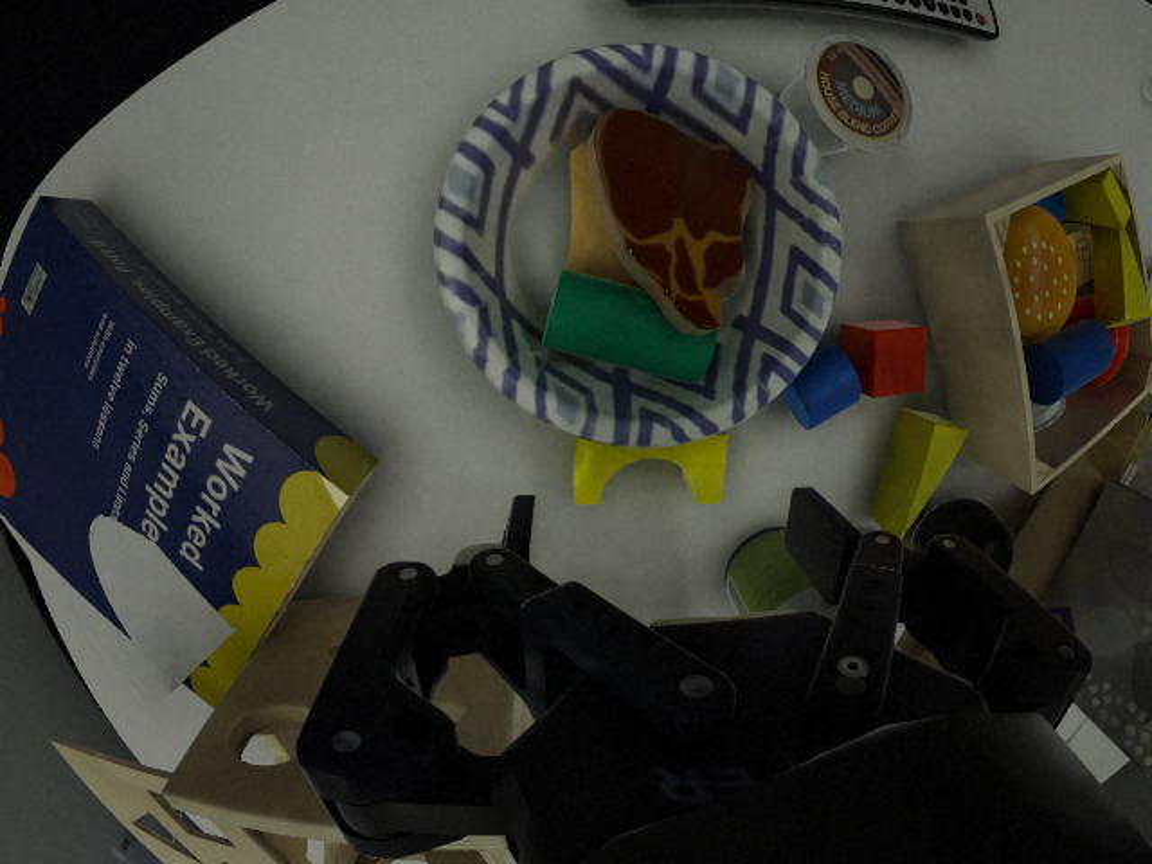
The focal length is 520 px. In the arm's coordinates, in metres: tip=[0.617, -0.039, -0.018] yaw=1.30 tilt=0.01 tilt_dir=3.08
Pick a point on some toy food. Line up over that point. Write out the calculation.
Toy food: at (683, 184)
Going straight down, the gripper lands at: (636, 443)
Offset right in the image ~ 0.012 m
Offset up in the image ~ 0.107 m
Image right, in the arm's axes = (cos(yaw), sin(yaw)) = (cos(1.30), sin(1.30)) = (0.267, 0.964)
Image up, in the arm's axes = (-sin(yaw), cos(yaw)) = (-0.964, 0.267)
Move = offset right * image right + offset up * image up = 0.012 * (0.267, 0.964) + 0.107 * (-0.964, 0.267) = (-0.100, 0.040) m
Target = tip + move = (0.617, -0.039) + (-0.100, 0.040) = (0.517, 0.001) m
Length of the move = sqrt((-0.100)**2 + 0.040**2) = 0.108 m
Lined up to begin with (within 0.02 m)? 0.108 >= 0.02, so no
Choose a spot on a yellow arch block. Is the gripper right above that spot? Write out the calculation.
Yellow arch block: at (593, 461)
Going straight down, the gripper lands at: (636, 443)
Offset right in the image ~ -0.020 m
Offset up in the image ~ 0.003 m
Image right, in the arm's axes = (cos(yaw), sin(yaw)) = (cos(1.30), sin(1.30)) = (0.267, 0.964)
Image up, in the arm's axes = (-sin(yaw), cos(yaw)) = (-0.964, 0.267)
Move = offset right * image right + offset up * image up = -0.020 * (0.267, 0.964) + 0.003 * (-0.964, 0.267) = (-0.008, -0.018) m
Target = tip + move = (0.617, -0.039) + (-0.008, -0.018) = (0.609, -0.057) m
Length of the move = sqrt((-0.008)**2 + (-0.018)**2) = 0.01970 m
Lined up (within 0.02 m)? 0.01970 < 0.02, so yes
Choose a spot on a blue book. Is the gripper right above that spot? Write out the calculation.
Blue book: at (146, 425)
Going straight down, the gripper lands at: (636, 443)
Offset right in the image ~ -0.218 m
Offset up in the image ~ 0.023 m
Image right, in the arm's axes = (cos(yaw), sin(yaw)) = (cos(1.30), sin(1.30)) = (0.267, 0.964)
Image up, in the arm's axes = (-sin(yaw), cos(yaw)) = (-0.964, 0.267)
Move = offset right * image right + offset up * image up = -0.218 * (0.267, 0.964) + 0.023 * (-0.964, 0.267) = (-0.080, -0.204) m
Target = tip + move = (0.617, -0.039) + (-0.080, -0.204) = (0.537, -0.243) m
Length of the move = sqrt((-0.080)**2 + (-0.204)**2) = 0.219 m
Lined up (within 0.02 m)? 0.219 >= 0.02, so no
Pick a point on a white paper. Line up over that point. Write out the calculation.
White paper: at (170, 652)
Going straight down, the gripper lands at: (636, 443)
Offset right in the image ~ -0.254 m
Offset up in the image ~ -0.106 m
Image right, in the arm's axes = (cos(yaw), sin(yaw)) = (cos(1.30), sin(1.30)) = (0.267, 0.964)
Image up, in the arm's axes = (-sin(yaw), cos(yaw)) = (-0.964, 0.267)
Move = offset right * image right + offset up * image up = -0.254 * (0.267, 0.964) + (-0.106) * (-0.964, 0.267) = (0.034, -0.273) m
Target = tip + move = (0.617, -0.039) + (0.034, -0.273) = (0.651, -0.312) m
Length of the move = sqrt(0.034**2 + (-0.273)**2) = 0.275 m
Lined up to begin with (within 0.02 m)? 0.275 >= 0.02, so no
